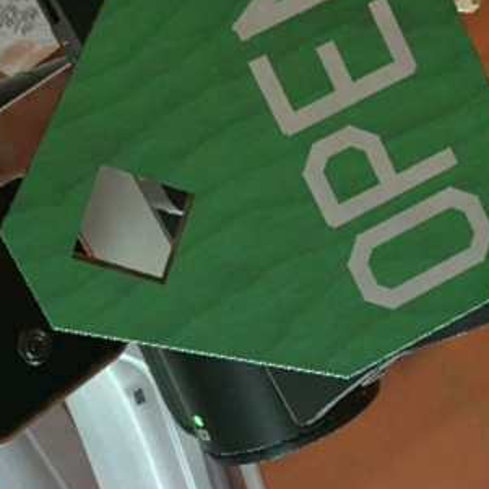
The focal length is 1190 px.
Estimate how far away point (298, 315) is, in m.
0.180
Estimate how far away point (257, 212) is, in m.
0.177
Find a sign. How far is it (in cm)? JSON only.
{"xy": [299, 117], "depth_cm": 17.7}
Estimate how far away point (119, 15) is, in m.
0.170
